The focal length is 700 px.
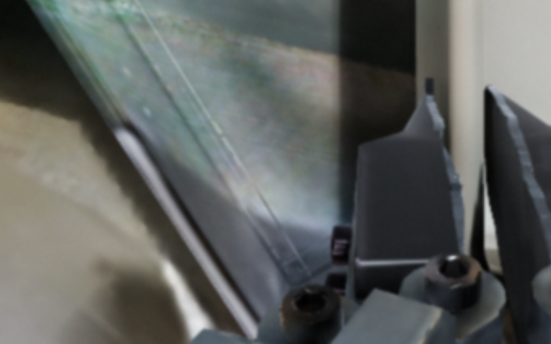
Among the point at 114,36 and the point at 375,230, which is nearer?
the point at 375,230

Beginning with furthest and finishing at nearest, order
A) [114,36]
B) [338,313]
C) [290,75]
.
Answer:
[290,75] → [114,36] → [338,313]

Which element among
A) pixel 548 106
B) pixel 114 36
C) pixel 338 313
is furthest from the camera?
pixel 114 36

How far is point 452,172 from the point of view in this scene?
86 mm

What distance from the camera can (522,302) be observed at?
0.08 meters

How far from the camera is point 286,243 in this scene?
27.6 cm

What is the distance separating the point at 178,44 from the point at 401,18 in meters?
0.09

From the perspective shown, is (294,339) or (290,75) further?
(290,75)

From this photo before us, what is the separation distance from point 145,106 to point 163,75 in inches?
1.77

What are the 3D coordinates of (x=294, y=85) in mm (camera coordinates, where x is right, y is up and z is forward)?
(8, 34, 276)

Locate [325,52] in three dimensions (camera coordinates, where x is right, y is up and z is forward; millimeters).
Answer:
(20, 46, 276)

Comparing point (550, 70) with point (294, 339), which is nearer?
point (294, 339)

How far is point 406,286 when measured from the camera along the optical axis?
2.55 inches

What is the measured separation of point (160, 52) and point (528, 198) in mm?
218

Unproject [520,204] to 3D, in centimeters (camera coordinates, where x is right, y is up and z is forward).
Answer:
(3.0, -0.4, 8.1)

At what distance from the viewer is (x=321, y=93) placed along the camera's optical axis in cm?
27.6

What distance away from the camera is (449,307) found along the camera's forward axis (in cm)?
6.1

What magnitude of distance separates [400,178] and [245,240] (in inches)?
6.70

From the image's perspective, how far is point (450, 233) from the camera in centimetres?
7.3

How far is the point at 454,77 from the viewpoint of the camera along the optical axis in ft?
0.34

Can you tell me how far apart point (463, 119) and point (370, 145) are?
0.02m

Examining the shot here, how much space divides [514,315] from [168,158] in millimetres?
151

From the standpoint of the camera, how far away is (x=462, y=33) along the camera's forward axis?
0.10 meters
